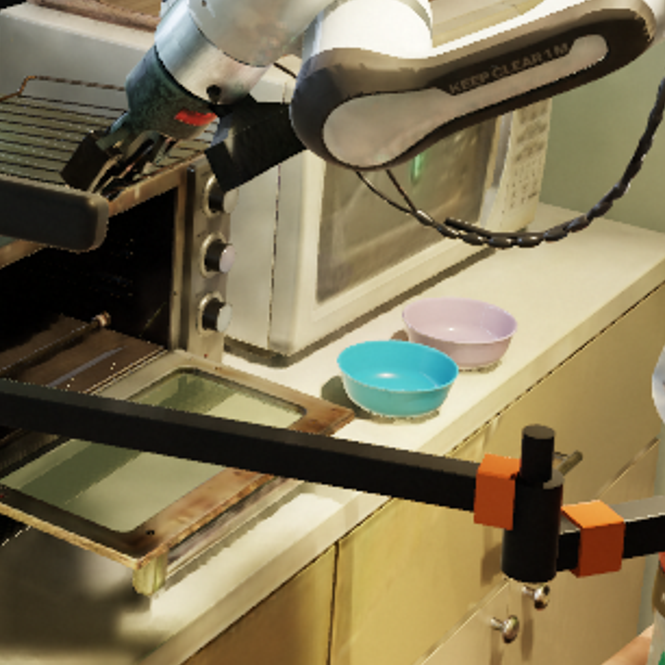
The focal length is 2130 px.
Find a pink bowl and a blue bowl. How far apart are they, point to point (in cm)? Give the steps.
Pink bowl: pixel (431, 327), depth ≈ 222.7 cm
Blue bowl: pixel (403, 377), depth ≈ 211.7 cm
Difference across the image ≈ 5.9 cm
Depth difference = 222.7 − 211.7 = 11.0 cm
Distance = √(difference across the image² + depth difference²) = √(5.9² + 11.0²) = 12.5 cm
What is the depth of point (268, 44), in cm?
159.7
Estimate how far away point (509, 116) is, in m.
2.375
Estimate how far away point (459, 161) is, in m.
2.321
